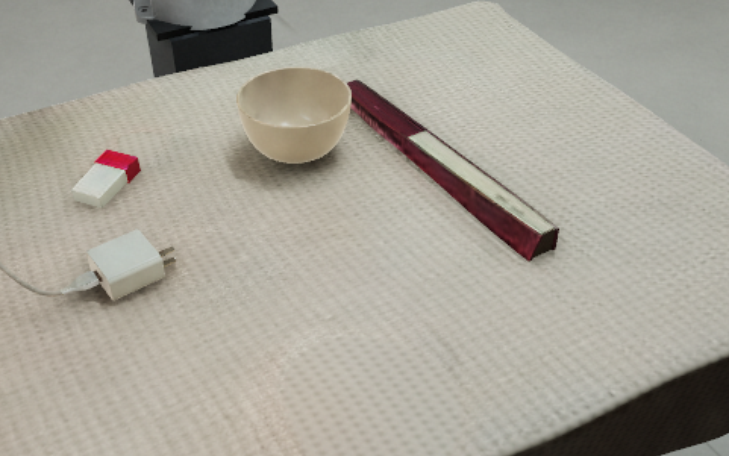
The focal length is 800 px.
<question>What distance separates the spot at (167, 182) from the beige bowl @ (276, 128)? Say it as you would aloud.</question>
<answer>Five inches</answer>
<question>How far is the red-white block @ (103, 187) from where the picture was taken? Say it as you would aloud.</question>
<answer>Thirty-one inches</answer>
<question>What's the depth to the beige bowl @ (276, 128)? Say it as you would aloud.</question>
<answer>Thirty-one inches</answer>
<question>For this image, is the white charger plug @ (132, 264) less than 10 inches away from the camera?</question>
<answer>No</answer>
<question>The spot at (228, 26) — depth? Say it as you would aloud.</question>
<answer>Forty-two inches</answer>
